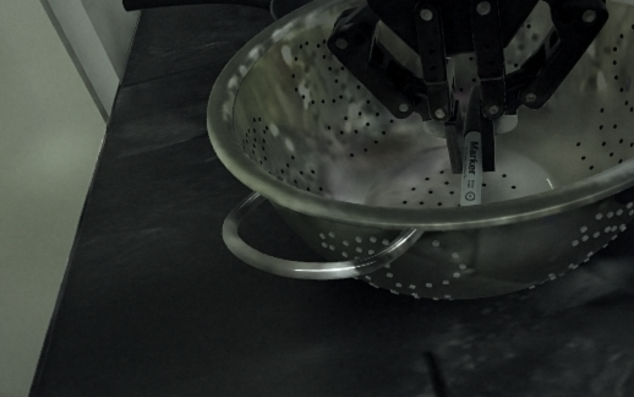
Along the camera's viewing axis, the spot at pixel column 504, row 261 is 23.8 centimetres out.
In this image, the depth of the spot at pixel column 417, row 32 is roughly 28.0 centimetres.
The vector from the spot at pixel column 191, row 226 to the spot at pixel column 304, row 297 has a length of 11.5 centimetres.
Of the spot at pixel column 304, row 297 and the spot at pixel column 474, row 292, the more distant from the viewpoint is the spot at pixel column 304, row 297.
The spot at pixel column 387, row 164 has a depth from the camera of 40.1 centimetres.
